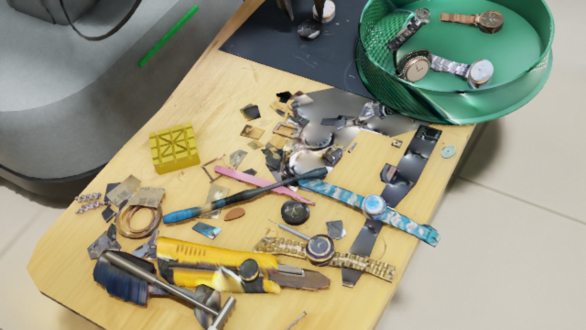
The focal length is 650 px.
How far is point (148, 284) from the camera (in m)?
0.714
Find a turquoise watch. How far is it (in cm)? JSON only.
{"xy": [384, 214], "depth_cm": 74.5}
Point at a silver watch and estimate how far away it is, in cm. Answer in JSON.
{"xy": [482, 74], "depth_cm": 84.5}
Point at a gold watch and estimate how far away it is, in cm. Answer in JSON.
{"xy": [322, 249], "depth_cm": 72.1}
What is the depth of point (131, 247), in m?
0.773
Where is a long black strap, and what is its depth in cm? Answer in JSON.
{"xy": [419, 152], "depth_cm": 80.2}
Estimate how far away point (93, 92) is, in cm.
98.3
